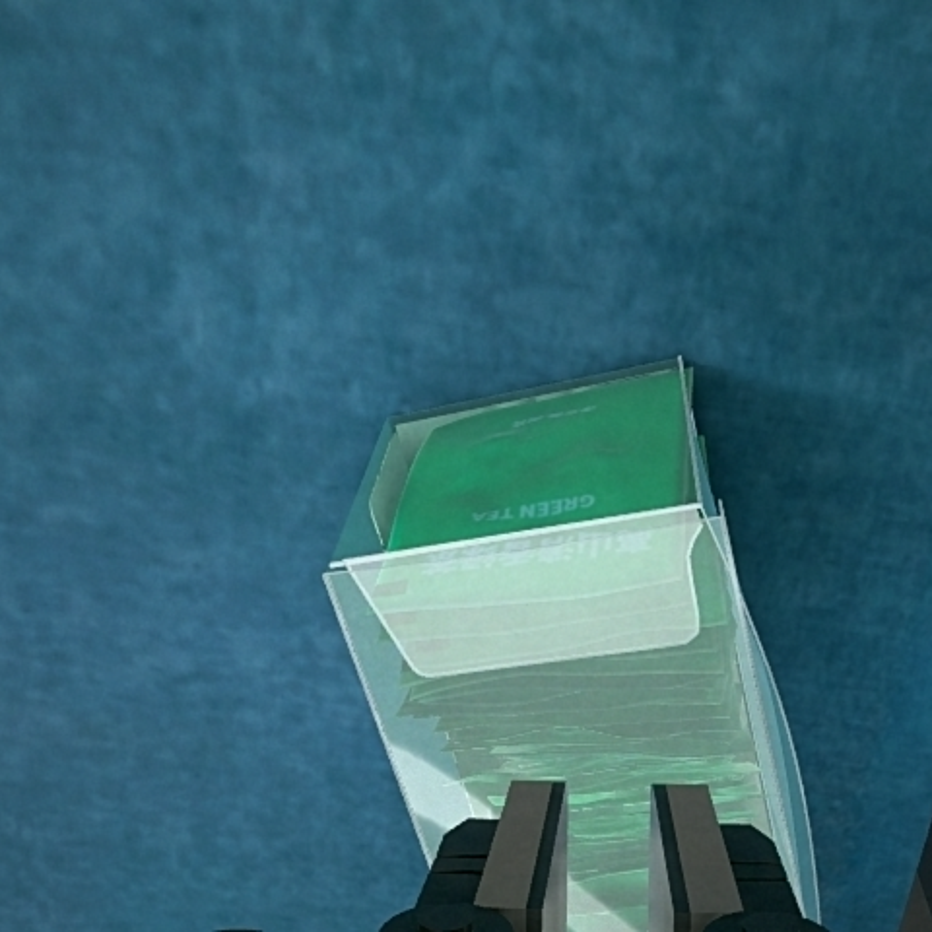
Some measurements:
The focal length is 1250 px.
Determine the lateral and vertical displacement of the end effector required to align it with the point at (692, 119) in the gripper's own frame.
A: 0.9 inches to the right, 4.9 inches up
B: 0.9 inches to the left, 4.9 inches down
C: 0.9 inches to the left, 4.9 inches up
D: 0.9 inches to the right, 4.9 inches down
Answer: A
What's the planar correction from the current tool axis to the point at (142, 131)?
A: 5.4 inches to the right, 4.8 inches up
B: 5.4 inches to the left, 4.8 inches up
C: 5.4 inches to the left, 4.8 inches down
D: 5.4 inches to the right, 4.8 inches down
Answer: B
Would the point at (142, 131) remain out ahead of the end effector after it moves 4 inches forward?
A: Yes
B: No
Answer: A
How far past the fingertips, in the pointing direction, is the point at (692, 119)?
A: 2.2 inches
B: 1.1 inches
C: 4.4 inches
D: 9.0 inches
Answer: D
